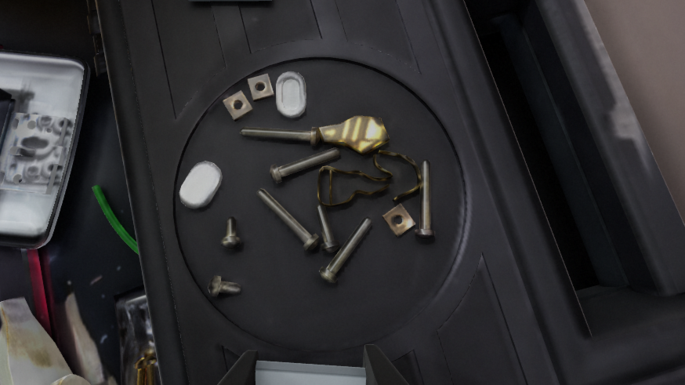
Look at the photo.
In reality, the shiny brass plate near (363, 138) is 12 mm wide.
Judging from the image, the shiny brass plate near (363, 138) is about 17 mm long.
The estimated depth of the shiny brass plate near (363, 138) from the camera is 127 mm.
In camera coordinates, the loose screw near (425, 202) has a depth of 123 mm.
